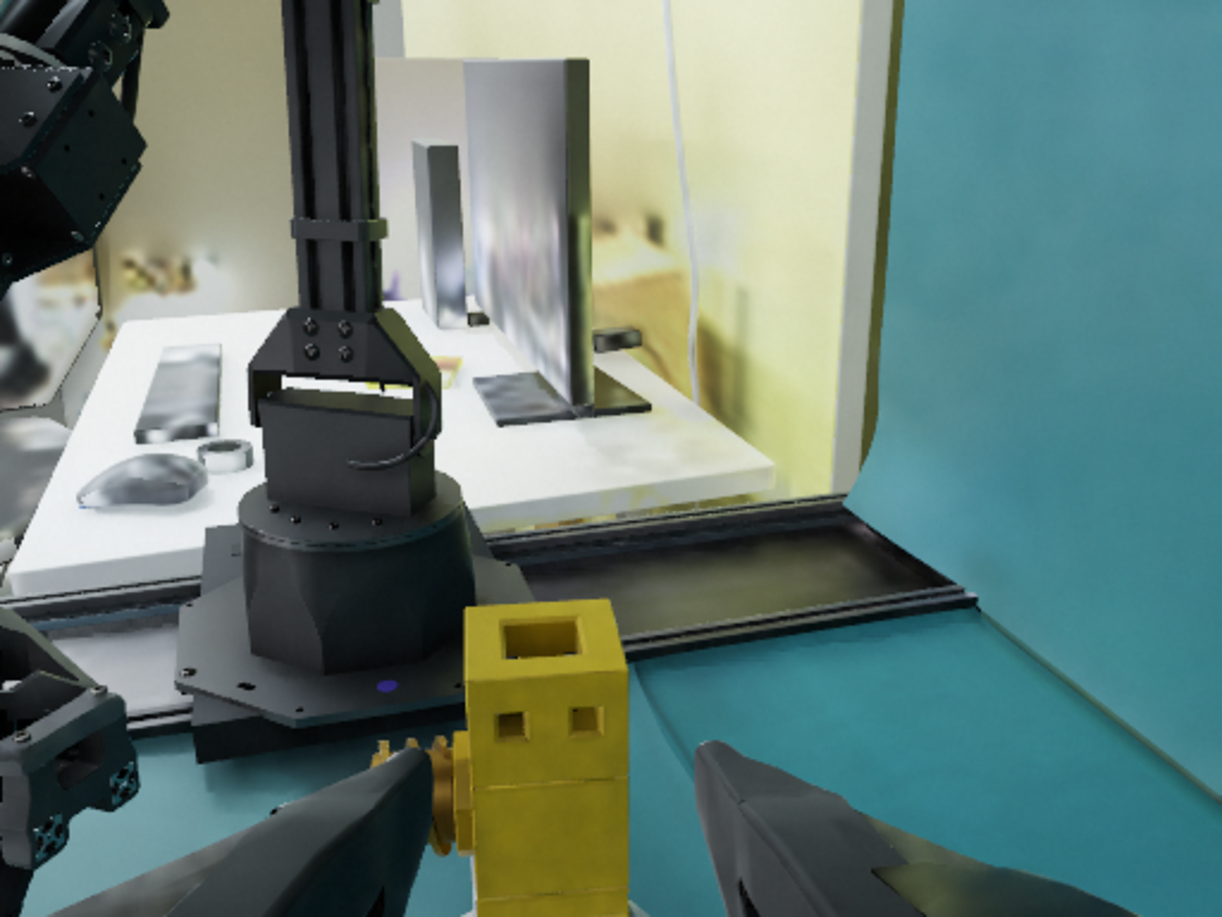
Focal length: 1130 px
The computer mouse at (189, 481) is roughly 0.047 metres across.
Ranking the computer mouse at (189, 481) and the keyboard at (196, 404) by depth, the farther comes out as the keyboard.
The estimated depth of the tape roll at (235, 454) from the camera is 1.071 metres.
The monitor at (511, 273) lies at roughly 1.327 metres from the camera.
